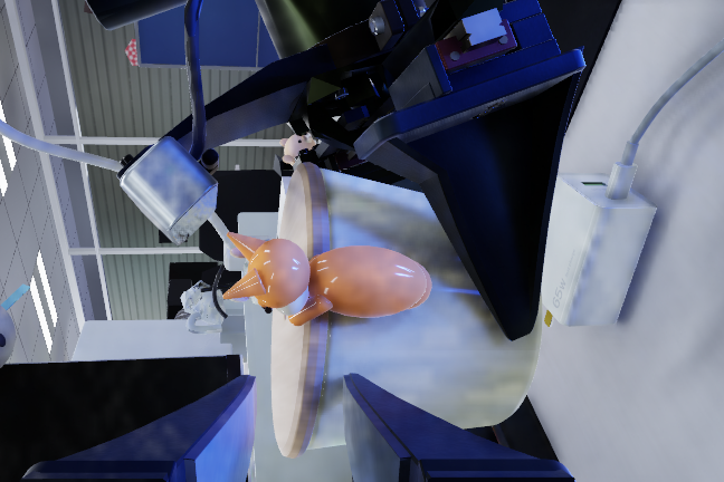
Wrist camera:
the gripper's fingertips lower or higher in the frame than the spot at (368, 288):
Lower.
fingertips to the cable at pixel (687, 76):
Right: 6 inches, then up: 3 inches, then forward: 4 inches.
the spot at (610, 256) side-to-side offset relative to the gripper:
Right: 6 inches.
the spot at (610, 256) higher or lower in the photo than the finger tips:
Higher.
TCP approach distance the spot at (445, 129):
1 inch.
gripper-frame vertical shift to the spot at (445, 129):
Up: 3 inches.
